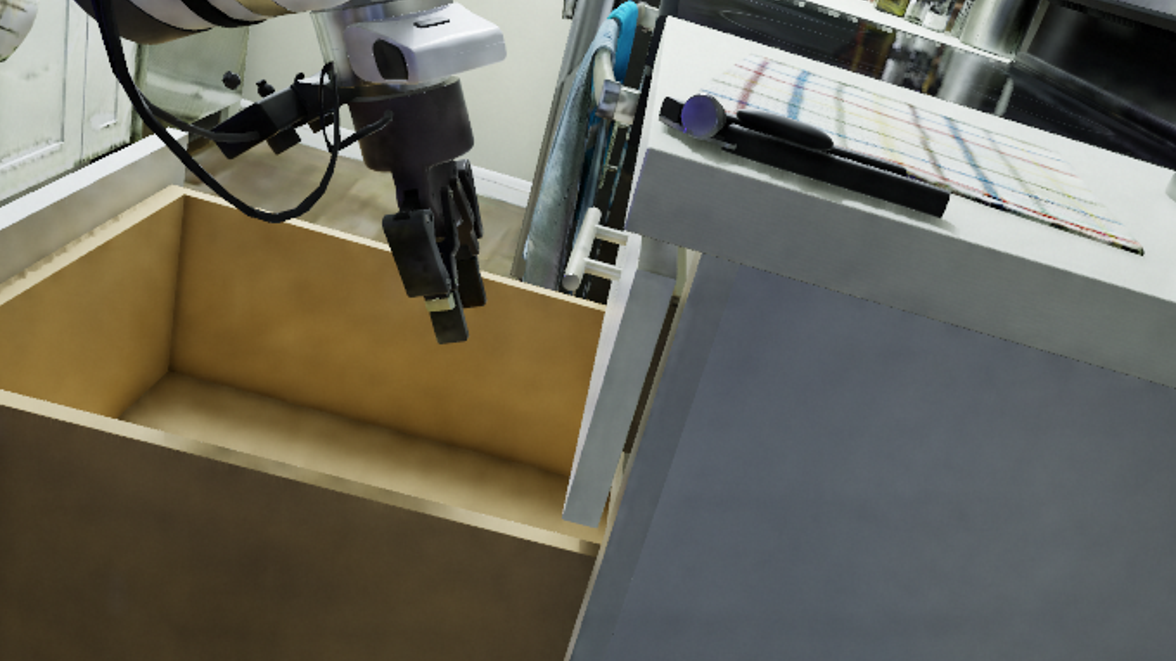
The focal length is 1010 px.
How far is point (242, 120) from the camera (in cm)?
60.0
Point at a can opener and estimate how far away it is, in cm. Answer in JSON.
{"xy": [734, 135], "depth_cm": 44.9}
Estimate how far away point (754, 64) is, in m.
0.73
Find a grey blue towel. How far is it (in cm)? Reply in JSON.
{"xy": [554, 253], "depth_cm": 115.6}
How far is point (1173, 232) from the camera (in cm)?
61.3
